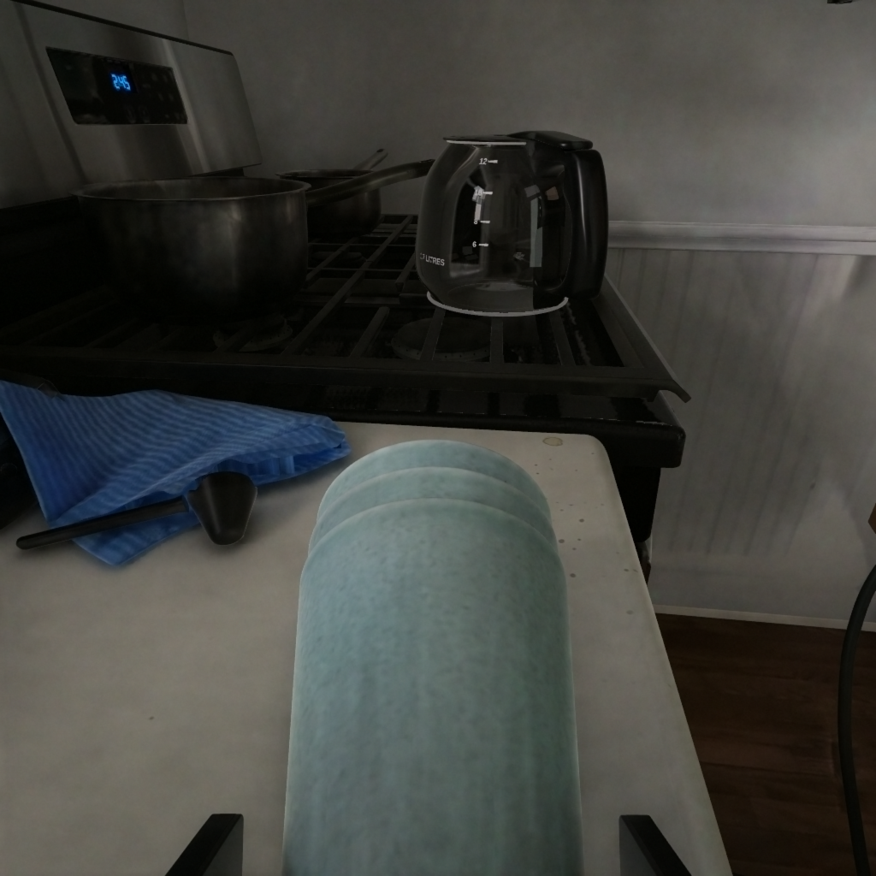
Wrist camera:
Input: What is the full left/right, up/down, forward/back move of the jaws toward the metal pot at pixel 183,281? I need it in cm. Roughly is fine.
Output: Using the gripper's own axes, the move from the fingertips to the metal pot at pixel 183,281 is 20 centimeters to the left, 25 centimeters up and 29 centimeters forward.
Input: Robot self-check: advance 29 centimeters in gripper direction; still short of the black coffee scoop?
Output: no
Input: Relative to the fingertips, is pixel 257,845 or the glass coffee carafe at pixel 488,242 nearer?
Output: For pixel 257,845 versus the glass coffee carafe, the item nearer the tool tip is pixel 257,845.
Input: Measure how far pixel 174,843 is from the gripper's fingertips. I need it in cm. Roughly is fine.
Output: From the fingertips, the distance to pixel 174,843 comes to 8 centimeters.
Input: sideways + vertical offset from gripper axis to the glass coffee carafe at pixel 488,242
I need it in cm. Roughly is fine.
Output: The sideways and vertical offset from the gripper's axis to the glass coffee carafe at pixel 488,242 is 4 centimeters to the right and 29 centimeters up.
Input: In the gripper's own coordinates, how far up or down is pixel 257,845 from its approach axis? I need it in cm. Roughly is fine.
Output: For the arm to point straight at pixel 257,845, its up/down shift in gripper coordinates is 2 centimeters down.
